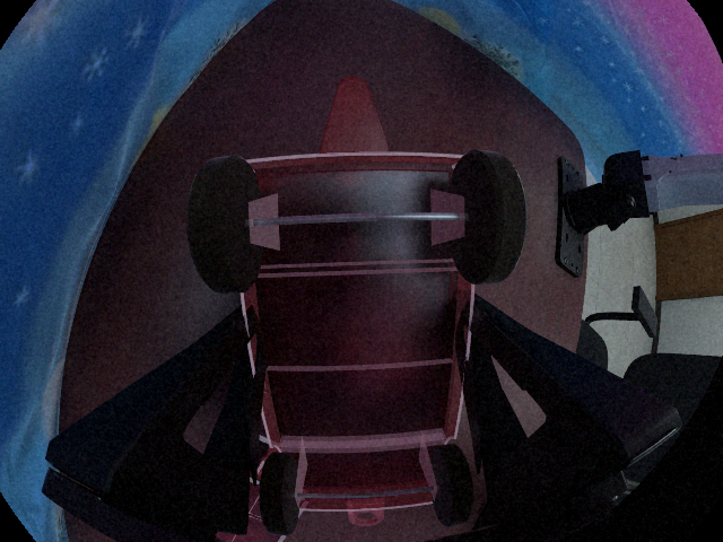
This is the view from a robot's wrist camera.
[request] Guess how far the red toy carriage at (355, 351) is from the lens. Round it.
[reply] Around 11 cm
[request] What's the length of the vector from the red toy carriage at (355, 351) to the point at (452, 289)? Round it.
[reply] Around 4 cm
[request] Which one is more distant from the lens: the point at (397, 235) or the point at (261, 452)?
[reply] The point at (261, 452)
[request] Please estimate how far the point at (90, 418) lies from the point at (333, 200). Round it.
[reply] Around 9 cm
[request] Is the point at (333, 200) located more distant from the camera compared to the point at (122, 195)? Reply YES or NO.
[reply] NO
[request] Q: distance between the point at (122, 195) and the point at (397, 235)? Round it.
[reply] Around 25 cm
